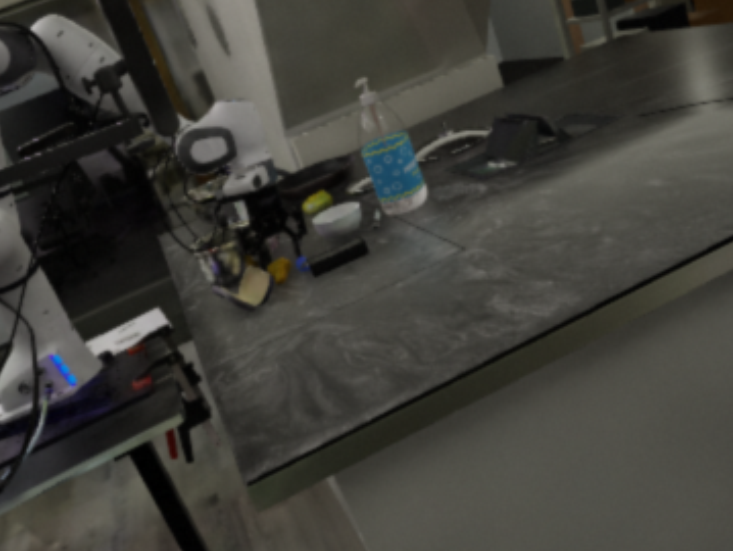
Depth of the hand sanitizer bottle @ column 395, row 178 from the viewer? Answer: Around 1.68 metres.
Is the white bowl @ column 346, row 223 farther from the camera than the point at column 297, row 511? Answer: No.
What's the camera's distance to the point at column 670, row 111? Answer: Around 1.71 metres.
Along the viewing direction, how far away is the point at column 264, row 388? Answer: Around 1.14 metres.
